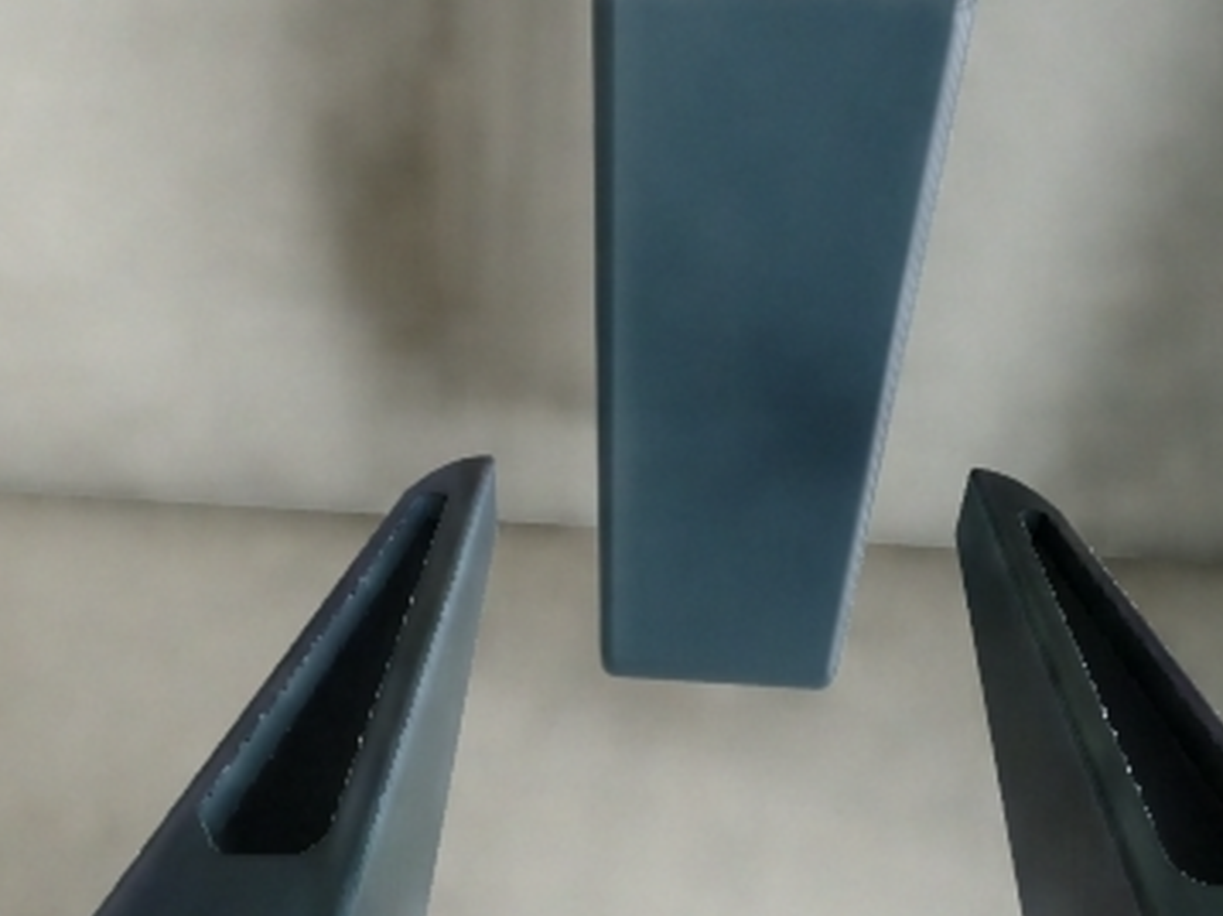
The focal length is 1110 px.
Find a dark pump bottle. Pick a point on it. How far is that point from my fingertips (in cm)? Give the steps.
Where the fingertips would meet: pixel (737, 517), depth ~ 11.9 cm
Dark pump bottle: pixel (725, 240), depth ~ 11.3 cm
Ahead = object depth - fingertip depth = 11.3 - 11.9 = -0.6 cm
Right of the fingertips ~ -0.2 cm
Down from the fingertips ~ -2.8 cm
Total distance = sqrt(ahead**2 + right**2 + down**2) = sqrt((-0.6)**2 + (-0.2)**2 + (-2.8)**2) = 2.9 cm
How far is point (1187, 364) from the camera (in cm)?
19.3
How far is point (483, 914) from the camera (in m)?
0.165
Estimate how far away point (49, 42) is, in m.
0.165
